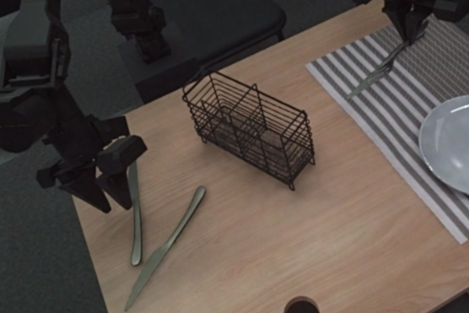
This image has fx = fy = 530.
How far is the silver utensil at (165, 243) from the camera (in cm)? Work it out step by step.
Physical size ≈ 21.2 cm
Edges: (127, 300), (204, 187)
Size in the image = √((204 − 127)² + (300 − 187)²) = 137 px
Distance = focal length × physical size ÷ size in the image = 530 × 21.2 ÷ 137 = 82.0 cm
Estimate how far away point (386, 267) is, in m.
0.78
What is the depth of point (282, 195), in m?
0.88
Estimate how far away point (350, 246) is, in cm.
80.5
